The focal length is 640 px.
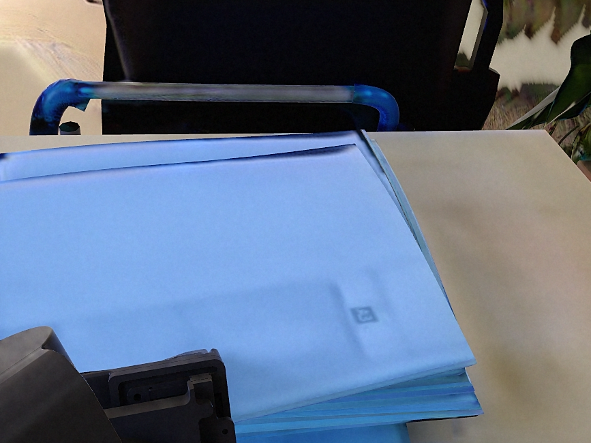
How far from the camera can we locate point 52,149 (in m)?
0.494

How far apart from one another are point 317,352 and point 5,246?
22.0 centimetres

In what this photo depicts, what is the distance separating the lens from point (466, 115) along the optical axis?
89.8 centimetres

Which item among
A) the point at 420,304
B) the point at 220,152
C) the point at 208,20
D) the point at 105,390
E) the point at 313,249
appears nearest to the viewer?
the point at 105,390

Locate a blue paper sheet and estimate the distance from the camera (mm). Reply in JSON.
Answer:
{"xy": [266, 424], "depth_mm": 418}

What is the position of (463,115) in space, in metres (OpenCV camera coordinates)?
(0.229, -0.145, 0.897)

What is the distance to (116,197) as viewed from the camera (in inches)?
17.97

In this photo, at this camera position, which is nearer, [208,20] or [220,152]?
[220,152]

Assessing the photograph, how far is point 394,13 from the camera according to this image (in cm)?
77.1

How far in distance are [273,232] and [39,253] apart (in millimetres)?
158

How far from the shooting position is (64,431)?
0.139 m

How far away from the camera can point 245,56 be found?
0.778 metres

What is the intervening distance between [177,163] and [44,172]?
103 millimetres

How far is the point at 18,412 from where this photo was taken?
0.443 feet

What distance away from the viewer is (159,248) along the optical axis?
0.432m

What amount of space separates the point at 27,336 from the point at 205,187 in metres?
0.299

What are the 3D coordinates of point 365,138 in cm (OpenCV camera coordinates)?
(5.6, -6.8, 52.7)

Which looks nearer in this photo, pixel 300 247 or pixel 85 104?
pixel 300 247
